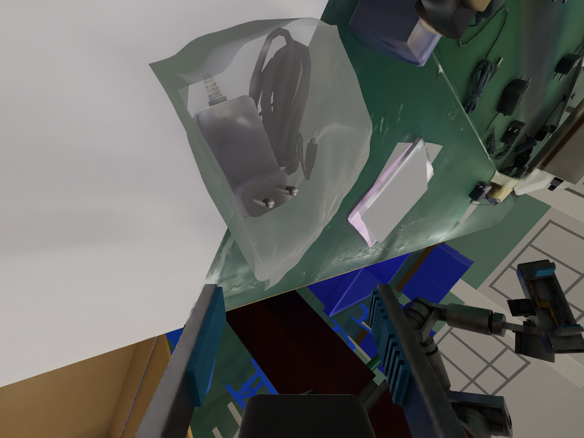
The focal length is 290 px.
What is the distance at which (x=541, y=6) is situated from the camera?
463mm

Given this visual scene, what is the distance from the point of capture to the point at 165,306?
0.809ft

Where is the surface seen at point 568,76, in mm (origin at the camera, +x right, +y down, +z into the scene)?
(957, -492, 1009)

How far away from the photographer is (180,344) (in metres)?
0.111

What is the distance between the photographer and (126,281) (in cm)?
20.3

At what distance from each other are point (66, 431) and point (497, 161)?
4.351 feet

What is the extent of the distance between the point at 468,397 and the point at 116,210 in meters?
0.948

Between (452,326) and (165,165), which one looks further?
(452,326)

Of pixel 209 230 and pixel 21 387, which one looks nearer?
pixel 209 230

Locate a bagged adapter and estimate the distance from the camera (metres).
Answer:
(295, 132), 0.145 metres

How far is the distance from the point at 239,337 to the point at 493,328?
59.2 cm

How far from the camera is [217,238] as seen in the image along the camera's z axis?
24.0 centimetres

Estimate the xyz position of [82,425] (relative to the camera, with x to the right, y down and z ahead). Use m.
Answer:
(-0.277, 0.272, 0.381)

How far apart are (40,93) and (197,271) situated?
16.4 cm

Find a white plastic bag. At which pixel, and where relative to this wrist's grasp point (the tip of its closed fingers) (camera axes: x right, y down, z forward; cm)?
[415, 176], offset (18.0, -10.6, 28.3)

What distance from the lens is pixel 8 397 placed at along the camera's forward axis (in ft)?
0.903

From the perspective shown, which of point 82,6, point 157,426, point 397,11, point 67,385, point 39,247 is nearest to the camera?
point 157,426

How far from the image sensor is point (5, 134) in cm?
11.6

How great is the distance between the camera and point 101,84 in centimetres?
12.8

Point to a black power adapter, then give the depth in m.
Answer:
(511, 104), 0.591 m
